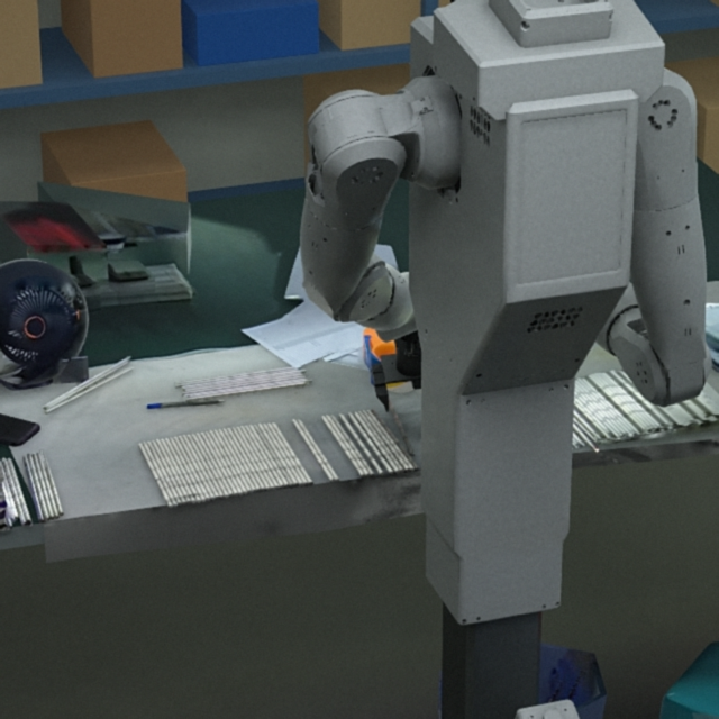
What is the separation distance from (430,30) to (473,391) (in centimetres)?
51.3

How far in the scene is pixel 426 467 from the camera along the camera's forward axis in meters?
3.79

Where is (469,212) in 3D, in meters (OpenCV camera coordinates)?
(0.149, -0.199, 3.445)

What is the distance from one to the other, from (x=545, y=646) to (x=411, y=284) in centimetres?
109.5

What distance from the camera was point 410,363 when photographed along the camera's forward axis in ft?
14.16

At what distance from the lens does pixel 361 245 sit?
11.843ft

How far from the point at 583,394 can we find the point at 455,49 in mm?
1320

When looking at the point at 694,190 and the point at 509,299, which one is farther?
the point at 694,190

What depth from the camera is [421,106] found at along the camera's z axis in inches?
135.14

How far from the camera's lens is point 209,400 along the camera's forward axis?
4483 millimetres

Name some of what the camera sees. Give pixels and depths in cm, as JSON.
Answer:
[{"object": "dark phone", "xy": [16, 438], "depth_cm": 435.6}]

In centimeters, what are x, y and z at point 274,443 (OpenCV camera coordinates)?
(-14.5, 14.3, 434.3)

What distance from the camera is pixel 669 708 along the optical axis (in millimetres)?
4432

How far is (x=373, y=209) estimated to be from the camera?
11.576 feet

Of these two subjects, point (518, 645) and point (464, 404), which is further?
point (518, 645)

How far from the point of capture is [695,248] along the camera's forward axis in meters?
3.64

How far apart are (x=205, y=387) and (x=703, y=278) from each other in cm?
117.3

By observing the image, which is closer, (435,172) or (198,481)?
(435,172)
